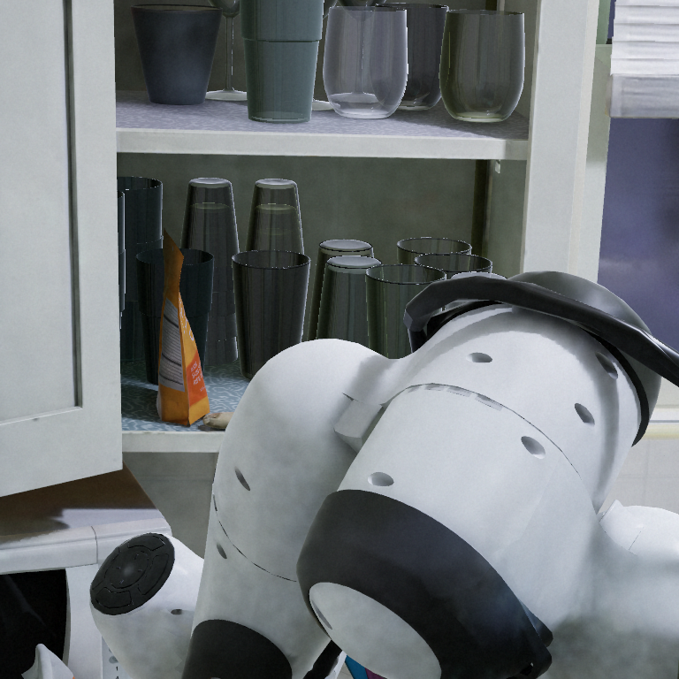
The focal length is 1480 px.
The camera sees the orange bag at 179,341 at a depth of one hundred forty-eight centimetres.
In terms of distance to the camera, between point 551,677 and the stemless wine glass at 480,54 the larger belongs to the stemless wine glass at 480,54.
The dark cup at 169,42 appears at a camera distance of one hundred fifty-five centimetres.
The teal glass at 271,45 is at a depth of one hundred forty-four centimetres.
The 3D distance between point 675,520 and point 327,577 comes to eighteen centimetres.
